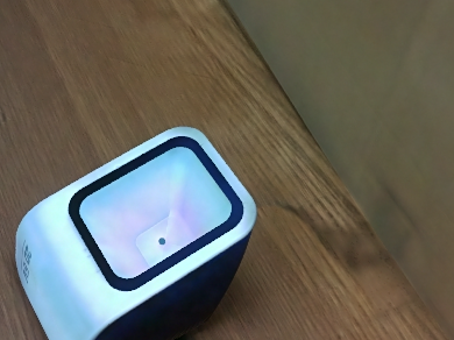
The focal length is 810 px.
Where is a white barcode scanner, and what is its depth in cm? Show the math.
Position in the image: (182, 252)
Opposite edges: (34, 310), (247, 192)
Apparent size = √((247 − 34)² + (310 − 192)²) = 244 px
Actual size ≈ 13.7 cm
Distance = focal length × actual size ÷ apparent size = 810 × 13.7 ÷ 244 = 45.5 cm
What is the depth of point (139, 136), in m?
0.595
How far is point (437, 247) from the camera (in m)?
0.521
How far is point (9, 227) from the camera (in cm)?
51.1
